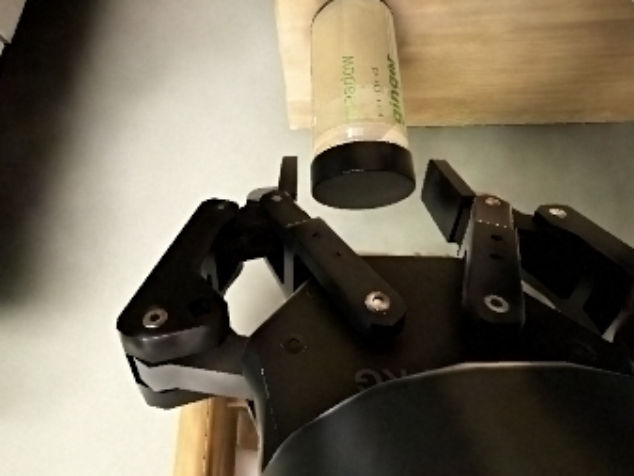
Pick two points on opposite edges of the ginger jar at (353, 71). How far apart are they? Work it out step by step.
Real size ~ 4.3 cm
Edges: (310, 76), (398, 67)
Apparent size = sqrt((398 - 310)**2 + (76 - 67)**2) = 88 px
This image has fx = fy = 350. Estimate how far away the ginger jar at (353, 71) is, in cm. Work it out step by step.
Distance from the camera = focal length * real size / apparent size = 350 * 4.3 / 88 = 17.1 cm
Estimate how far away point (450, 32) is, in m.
0.21
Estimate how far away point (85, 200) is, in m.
0.30
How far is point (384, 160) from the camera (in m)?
0.15
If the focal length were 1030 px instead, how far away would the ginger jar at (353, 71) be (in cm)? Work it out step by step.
Distance from the camera = focal length * real size / apparent size = 1030 * 4.3 / 88 = 50.3 cm
